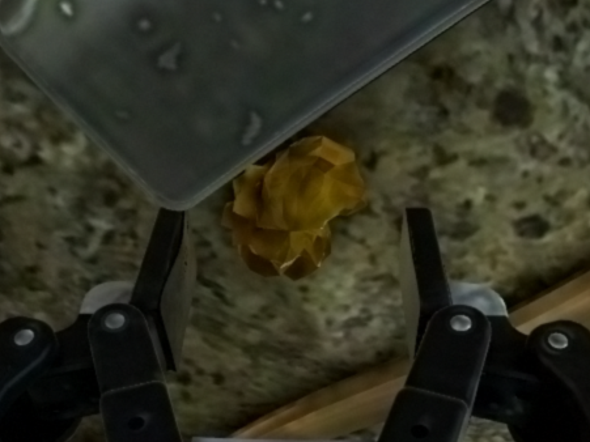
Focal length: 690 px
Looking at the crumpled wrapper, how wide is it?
Maybe 3.9 cm.

